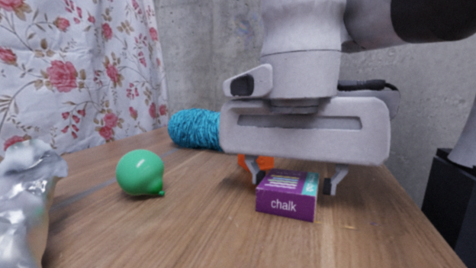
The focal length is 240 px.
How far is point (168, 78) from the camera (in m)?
1.17
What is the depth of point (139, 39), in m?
0.90
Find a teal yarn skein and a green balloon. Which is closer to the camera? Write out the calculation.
Teal yarn skein: pixel (194, 125), depth: about 59.1 cm
Green balloon: pixel (138, 169), depth: about 32.8 cm
Depths: 32.8 < 59.1
Answer: green balloon
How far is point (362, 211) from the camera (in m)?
0.30
